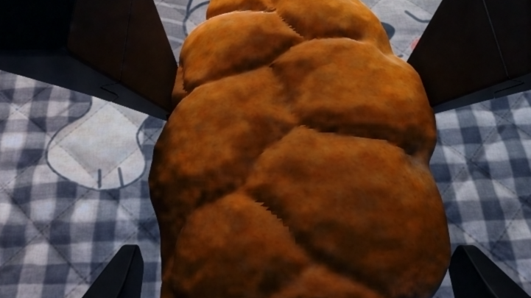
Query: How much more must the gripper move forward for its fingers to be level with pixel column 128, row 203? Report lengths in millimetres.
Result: 69 mm.
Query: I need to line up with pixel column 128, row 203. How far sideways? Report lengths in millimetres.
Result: Left by 73 mm.
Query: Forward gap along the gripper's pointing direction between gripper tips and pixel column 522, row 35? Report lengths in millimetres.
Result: 12 mm.
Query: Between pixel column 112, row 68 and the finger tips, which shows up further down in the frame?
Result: The finger tips.
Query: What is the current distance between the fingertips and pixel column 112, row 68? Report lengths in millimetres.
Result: 69 mm.
